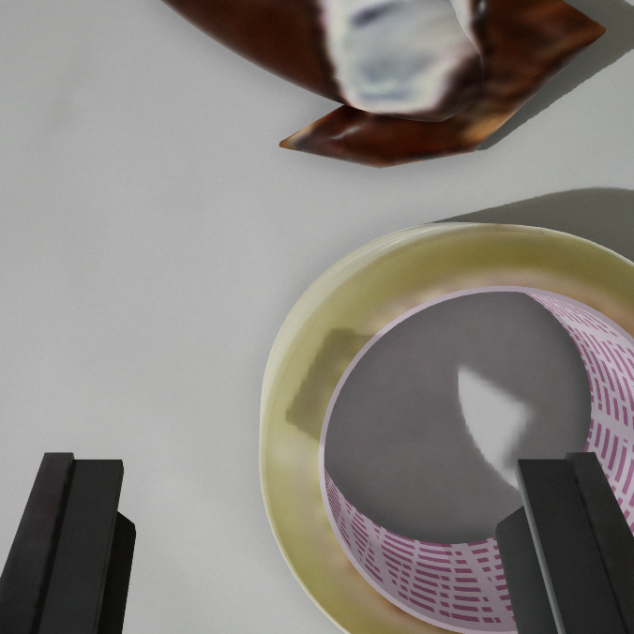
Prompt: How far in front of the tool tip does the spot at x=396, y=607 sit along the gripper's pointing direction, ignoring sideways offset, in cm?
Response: 1.0 cm

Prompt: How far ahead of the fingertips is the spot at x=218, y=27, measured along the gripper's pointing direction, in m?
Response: 0.103 m

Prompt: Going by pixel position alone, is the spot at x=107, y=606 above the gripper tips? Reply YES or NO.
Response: NO

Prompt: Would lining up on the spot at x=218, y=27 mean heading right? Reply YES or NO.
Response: NO

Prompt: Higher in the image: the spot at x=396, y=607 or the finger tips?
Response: the finger tips

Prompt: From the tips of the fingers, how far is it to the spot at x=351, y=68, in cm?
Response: 9.7 cm

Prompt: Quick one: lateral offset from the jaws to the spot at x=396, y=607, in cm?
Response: 2.1 cm to the right

